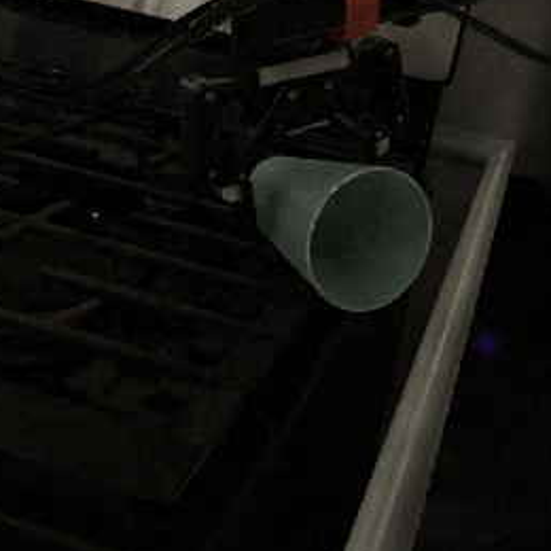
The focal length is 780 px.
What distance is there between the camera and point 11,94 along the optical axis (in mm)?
811

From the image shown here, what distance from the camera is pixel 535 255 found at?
0.691m

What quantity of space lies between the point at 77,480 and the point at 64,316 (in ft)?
0.513

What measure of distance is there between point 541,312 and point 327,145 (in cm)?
31.0

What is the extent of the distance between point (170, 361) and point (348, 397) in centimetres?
26.4

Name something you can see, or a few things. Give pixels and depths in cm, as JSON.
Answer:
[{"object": "light teal cup", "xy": [363, 263], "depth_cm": 52.1}]

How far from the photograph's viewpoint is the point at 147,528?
36.4cm

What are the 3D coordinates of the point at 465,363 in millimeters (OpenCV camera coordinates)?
(125, 56, 513)

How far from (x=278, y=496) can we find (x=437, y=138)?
1.854 feet

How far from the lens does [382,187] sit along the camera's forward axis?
50.5 cm

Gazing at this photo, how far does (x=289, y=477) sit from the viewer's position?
1.589 feet

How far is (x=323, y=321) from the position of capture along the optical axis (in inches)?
21.15

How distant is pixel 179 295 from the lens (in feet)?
1.981

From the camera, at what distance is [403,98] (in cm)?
50.3

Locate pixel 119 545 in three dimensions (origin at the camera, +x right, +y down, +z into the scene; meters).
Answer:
(-0.061, 0.108, 0.355)
